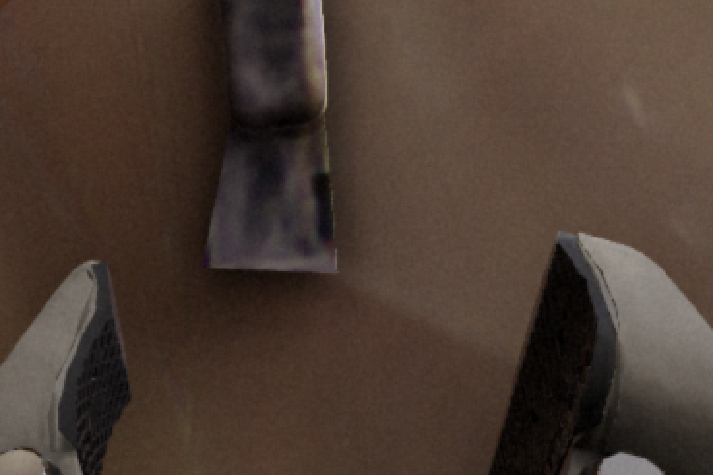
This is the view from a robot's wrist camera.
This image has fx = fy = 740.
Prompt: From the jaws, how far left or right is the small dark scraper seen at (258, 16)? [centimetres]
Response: Left by 1.8 cm.

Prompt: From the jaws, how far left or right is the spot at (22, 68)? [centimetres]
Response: Left by 8.4 cm.

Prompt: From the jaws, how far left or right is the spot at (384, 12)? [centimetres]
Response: Right by 1.3 cm.

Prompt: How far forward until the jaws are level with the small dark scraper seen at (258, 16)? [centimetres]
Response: 7.1 cm.

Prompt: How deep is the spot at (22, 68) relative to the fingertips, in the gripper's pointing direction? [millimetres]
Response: 80 mm.

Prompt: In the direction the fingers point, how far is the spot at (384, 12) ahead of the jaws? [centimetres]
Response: 8.4 cm.

